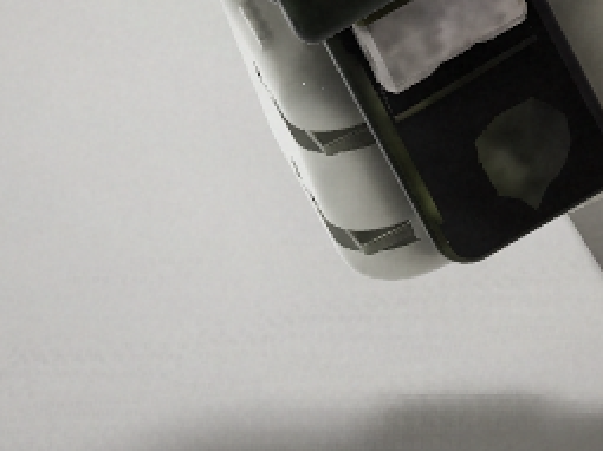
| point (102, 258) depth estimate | 20.2 in. |
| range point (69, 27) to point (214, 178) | 1.9 in. |
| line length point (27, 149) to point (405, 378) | 3.0 in. |
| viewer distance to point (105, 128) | 21.3 in. |
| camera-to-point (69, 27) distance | 22.3 in. |
